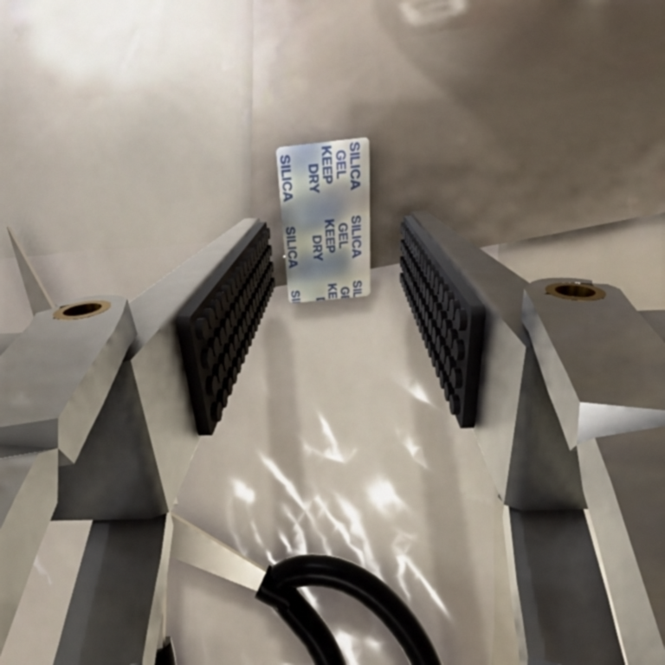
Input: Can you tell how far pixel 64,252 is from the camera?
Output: 15.3 cm.
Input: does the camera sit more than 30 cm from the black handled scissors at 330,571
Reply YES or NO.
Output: NO.
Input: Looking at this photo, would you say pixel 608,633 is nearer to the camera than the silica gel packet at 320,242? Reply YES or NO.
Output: YES.
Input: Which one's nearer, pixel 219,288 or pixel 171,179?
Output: Pixel 219,288.
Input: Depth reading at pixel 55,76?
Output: 15.7 cm.
